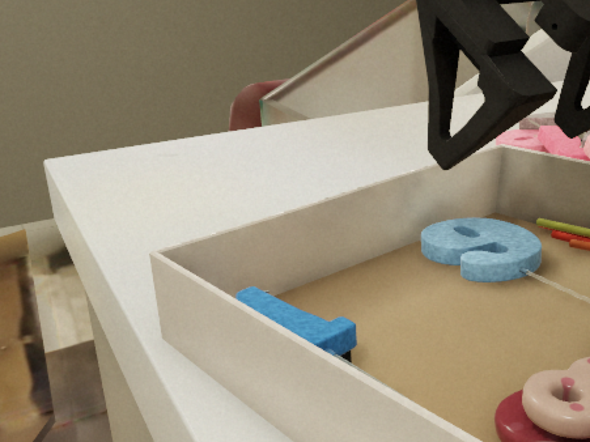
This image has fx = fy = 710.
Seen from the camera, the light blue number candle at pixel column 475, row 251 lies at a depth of 0.375 m.
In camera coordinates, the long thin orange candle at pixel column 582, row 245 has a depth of 0.390 m.
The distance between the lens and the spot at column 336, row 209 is 0.381 m.
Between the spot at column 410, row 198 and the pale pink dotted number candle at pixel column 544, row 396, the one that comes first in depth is the pale pink dotted number candle at pixel column 544, row 396.
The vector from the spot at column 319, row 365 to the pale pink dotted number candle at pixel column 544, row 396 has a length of 0.074 m.
